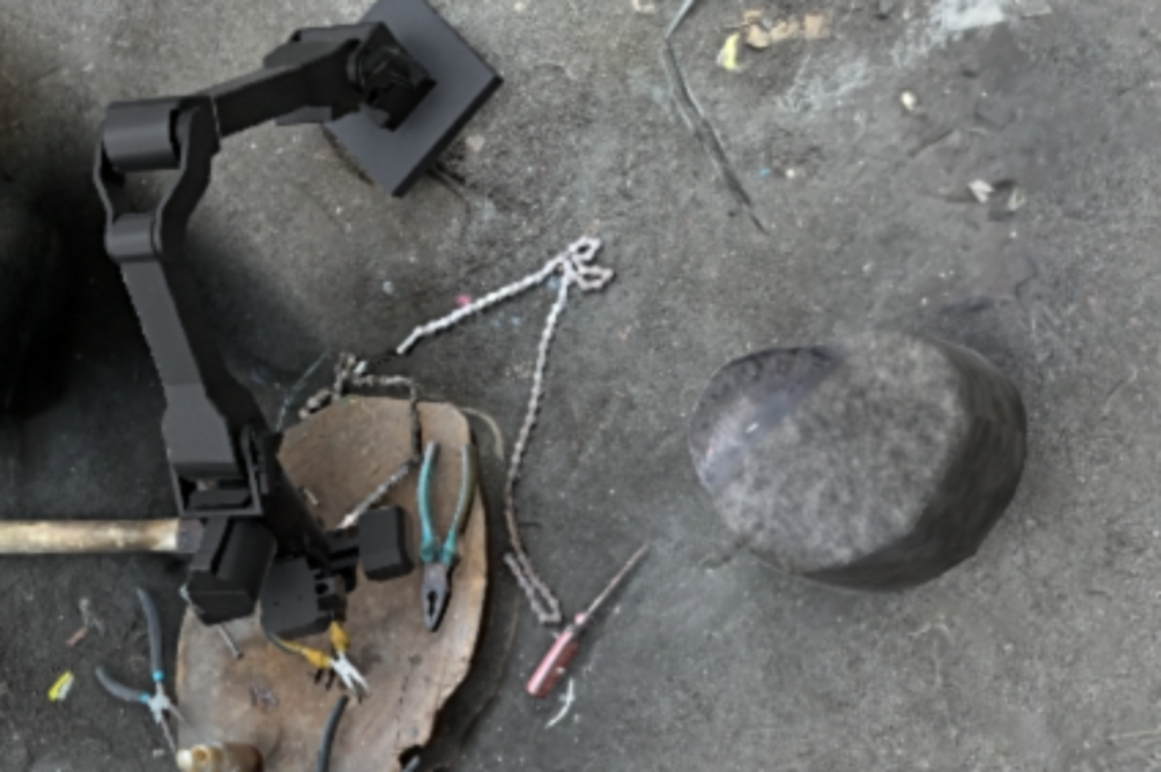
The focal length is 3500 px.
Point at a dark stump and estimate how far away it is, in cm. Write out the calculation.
Location: (880, 505)
Edge pixels: (709, 491), (1026, 437)
Span in pixels = sqrt((1026 - 709)**2 + (491 - 437)**2) = 322 px
Real span ~ 26.1 cm
Distance from the camera = focal length * real span / span in pixels = 3500 * 26.1 / 322 = 283.7 cm
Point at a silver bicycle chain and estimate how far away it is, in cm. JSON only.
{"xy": [527, 579], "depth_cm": 298.5}
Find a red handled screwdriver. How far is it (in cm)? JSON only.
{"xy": [565, 655], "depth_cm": 294.3}
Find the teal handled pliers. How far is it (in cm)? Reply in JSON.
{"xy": [447, 554], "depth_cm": 294.6}
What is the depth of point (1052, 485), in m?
2.842
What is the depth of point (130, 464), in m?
3.125
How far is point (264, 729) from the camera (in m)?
2.999
